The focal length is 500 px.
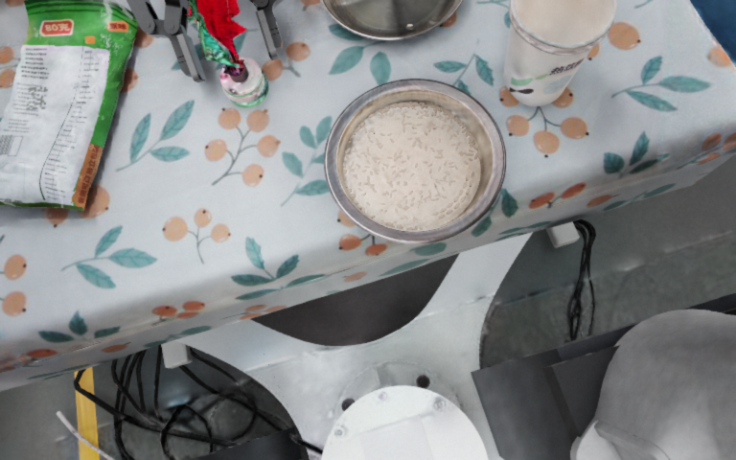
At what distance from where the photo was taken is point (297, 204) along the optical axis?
41.5 cm

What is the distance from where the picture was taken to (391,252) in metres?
0.43

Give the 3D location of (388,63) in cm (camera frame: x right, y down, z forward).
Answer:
(1.8, -14.8, 44.9)

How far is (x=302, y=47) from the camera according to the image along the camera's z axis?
1.514 ft

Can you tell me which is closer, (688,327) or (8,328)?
(688,327)

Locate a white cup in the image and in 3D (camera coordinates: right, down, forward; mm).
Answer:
(536, 79), at (129, -116, 387)

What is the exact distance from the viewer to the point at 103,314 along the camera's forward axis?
0.41 metres

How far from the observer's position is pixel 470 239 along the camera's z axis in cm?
47.9

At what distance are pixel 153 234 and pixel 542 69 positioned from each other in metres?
0.33

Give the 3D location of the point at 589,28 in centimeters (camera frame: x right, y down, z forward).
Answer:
(16.8, -15.3, 38.2)

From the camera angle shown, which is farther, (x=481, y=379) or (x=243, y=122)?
(x=481, y=379)

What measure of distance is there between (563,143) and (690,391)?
22.1 centimetres

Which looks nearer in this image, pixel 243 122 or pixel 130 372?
pixel 243 122

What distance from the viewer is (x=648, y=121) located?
0.41m

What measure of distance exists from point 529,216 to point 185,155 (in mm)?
310

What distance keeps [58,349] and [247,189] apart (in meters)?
0.21

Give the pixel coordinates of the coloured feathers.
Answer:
(236,81)

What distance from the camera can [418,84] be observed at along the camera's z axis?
392 millimetres

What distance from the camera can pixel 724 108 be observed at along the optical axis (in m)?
0.41
